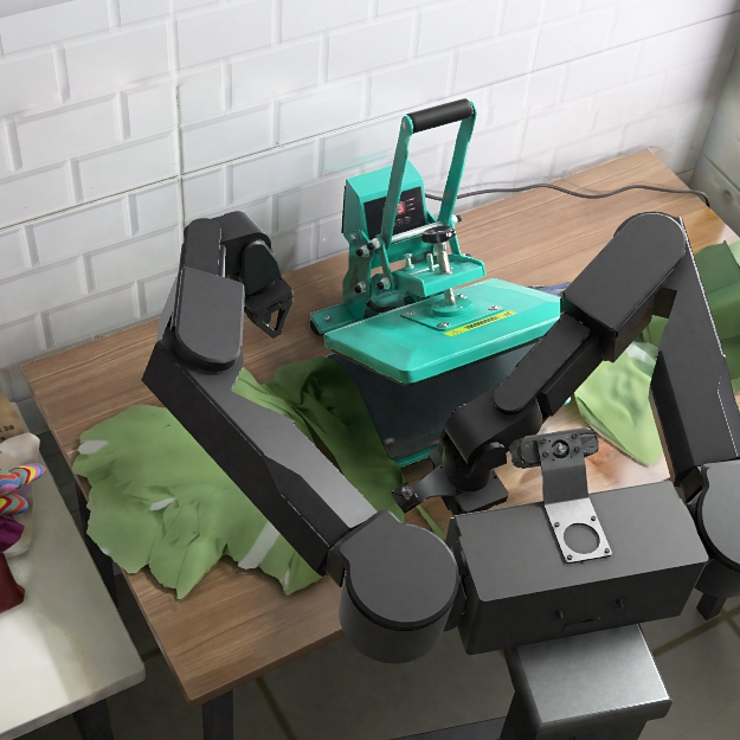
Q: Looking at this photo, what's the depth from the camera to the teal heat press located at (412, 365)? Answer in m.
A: 1.74 meters
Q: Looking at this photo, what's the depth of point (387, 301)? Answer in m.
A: 2.11 meters
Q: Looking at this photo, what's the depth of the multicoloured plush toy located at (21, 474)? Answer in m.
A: 1.87 meters
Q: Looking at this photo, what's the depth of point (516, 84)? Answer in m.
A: 2.17 meters
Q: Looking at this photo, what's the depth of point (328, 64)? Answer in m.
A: 1.93 meters
